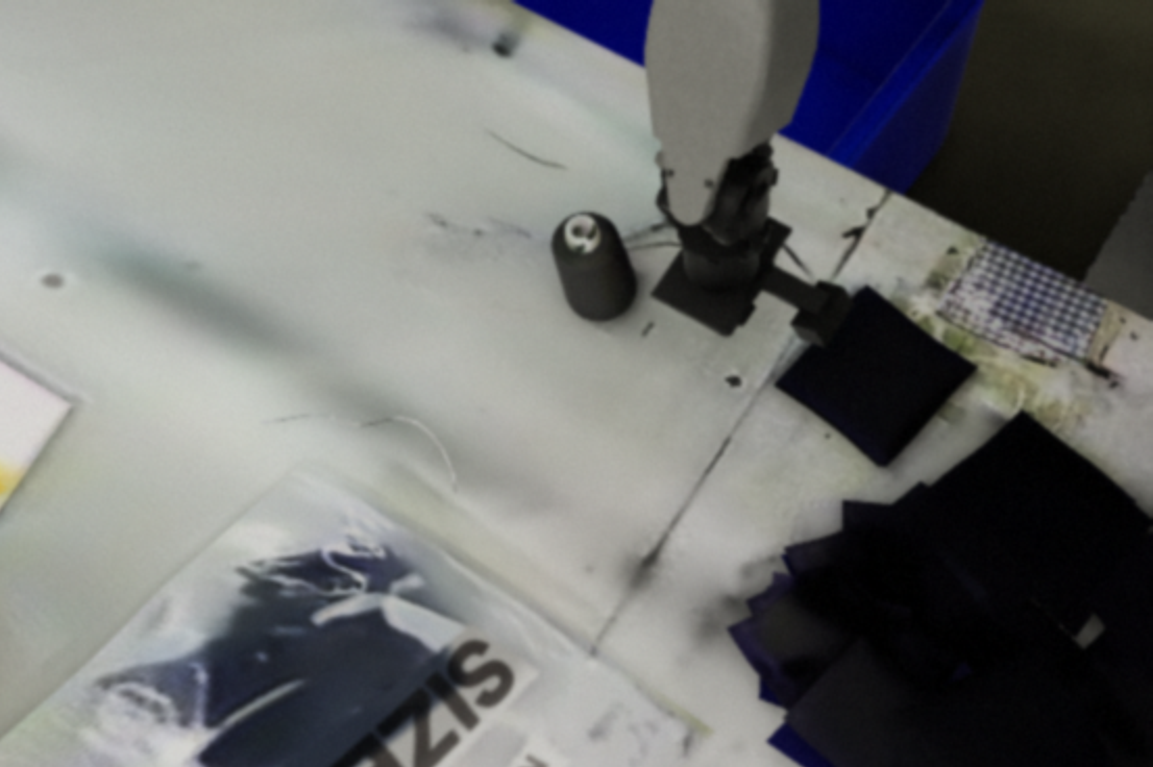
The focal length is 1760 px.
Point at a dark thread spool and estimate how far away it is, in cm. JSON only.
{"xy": [603, 286], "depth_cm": 142.8}
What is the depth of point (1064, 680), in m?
1.274
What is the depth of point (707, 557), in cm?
140.5
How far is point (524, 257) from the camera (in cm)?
151.7
